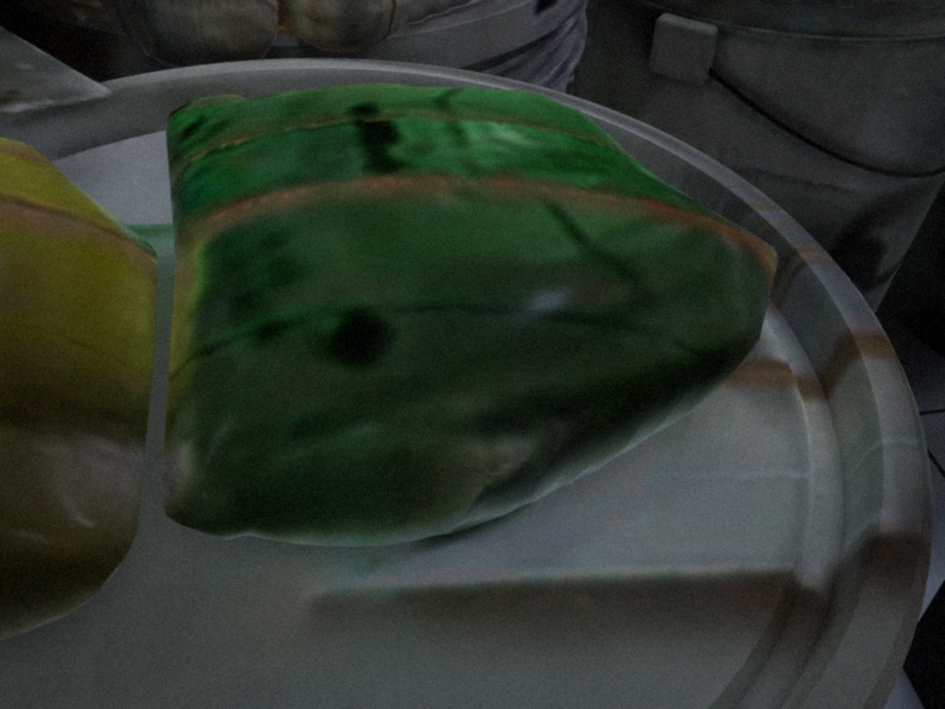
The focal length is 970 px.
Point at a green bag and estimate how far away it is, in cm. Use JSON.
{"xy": [396, 234], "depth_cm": 19.3}
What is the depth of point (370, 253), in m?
0.190
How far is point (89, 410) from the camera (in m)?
0.173
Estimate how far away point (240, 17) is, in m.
0.341
